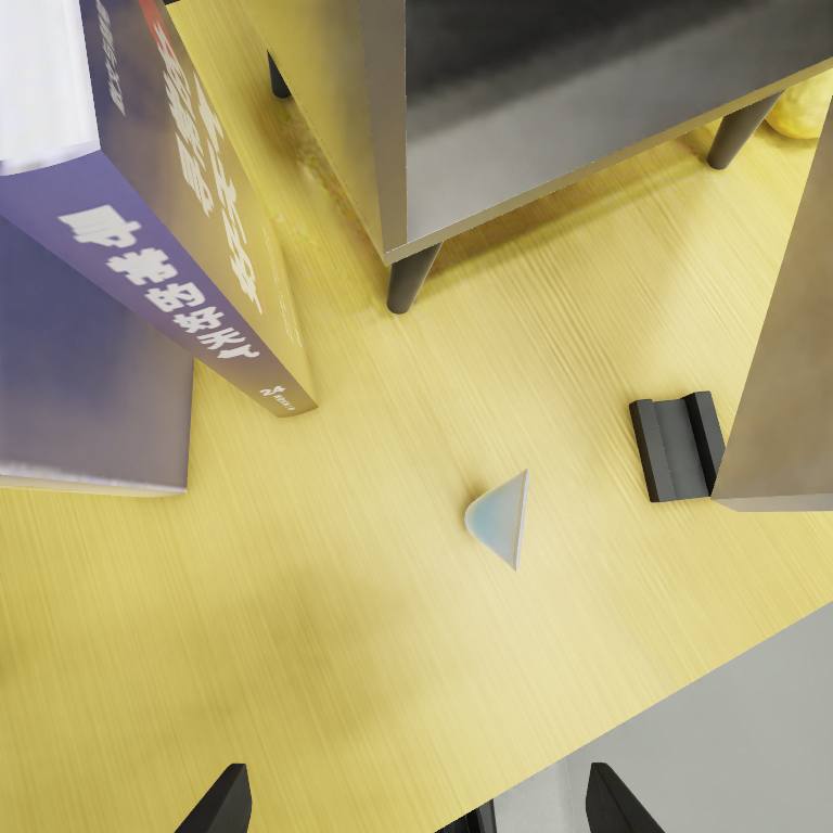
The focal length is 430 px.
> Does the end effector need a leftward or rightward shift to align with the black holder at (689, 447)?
The answer is right.
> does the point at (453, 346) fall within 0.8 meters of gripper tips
yes
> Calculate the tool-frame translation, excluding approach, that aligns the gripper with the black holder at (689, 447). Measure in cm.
It's 22.4 centimeters to the right and 2.8 centimeters down.
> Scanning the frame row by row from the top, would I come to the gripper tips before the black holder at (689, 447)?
No.
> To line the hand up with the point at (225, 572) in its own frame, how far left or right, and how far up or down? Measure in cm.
Aligning the claw with the point at (225, 572) in the gripper frame takes 15.0 centimeters to the left and 11.5 centimeters down.
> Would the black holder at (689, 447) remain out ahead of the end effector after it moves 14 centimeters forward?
yes
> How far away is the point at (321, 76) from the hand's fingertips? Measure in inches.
Close to 10.5 inches.
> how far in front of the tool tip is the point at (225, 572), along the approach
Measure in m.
Roughly 0.222 meters.
